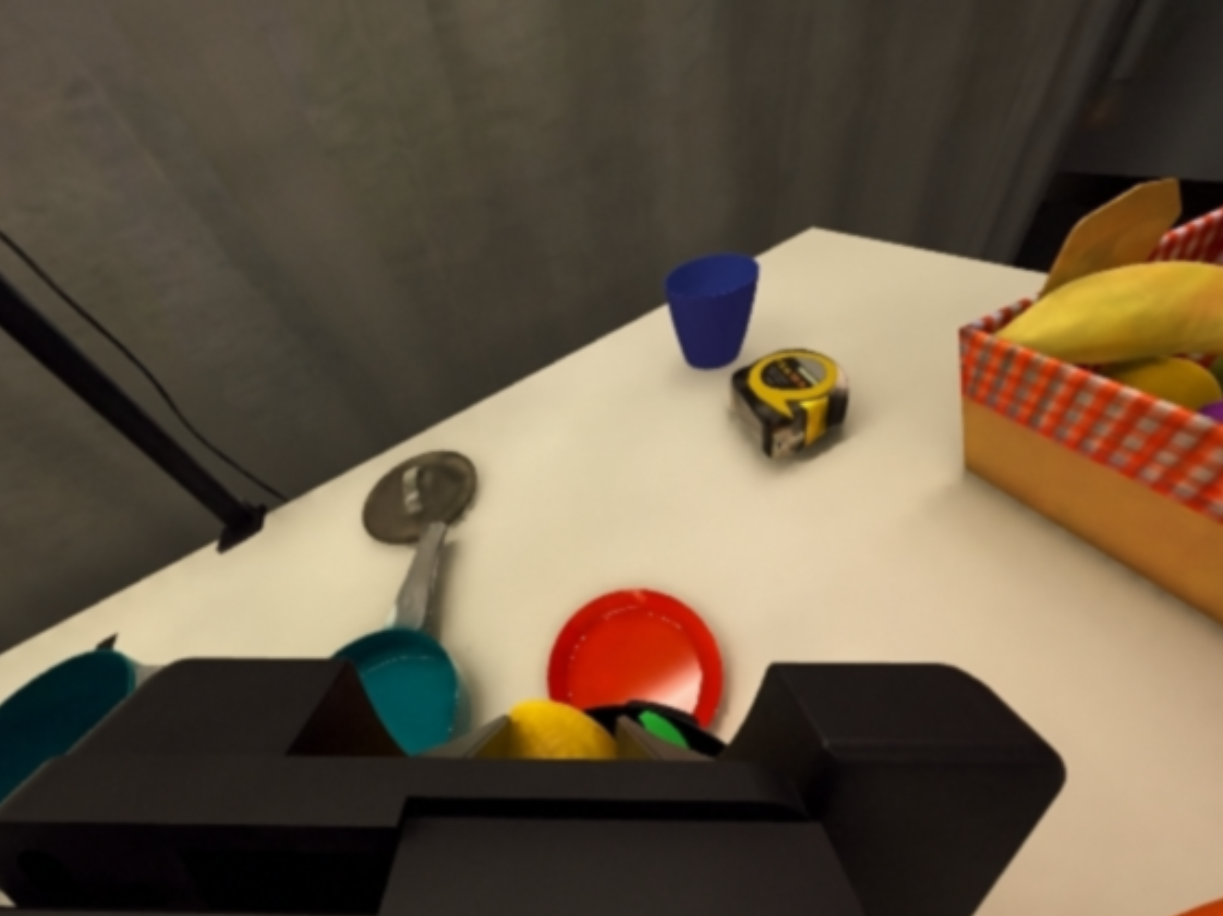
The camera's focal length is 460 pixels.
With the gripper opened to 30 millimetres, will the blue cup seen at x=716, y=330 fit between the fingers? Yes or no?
no

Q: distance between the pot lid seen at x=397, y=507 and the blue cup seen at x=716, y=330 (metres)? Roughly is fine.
They're about 0.32 metres apart.

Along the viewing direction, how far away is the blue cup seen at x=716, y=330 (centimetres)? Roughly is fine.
Around 40 centimetres.

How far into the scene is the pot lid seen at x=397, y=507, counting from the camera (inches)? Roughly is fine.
The depth is 16 inches.

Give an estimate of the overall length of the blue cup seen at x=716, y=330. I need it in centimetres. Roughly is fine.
10 centimetres end to end.

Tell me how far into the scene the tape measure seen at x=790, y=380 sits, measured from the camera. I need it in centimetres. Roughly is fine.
About 33 centimetres from the camera.

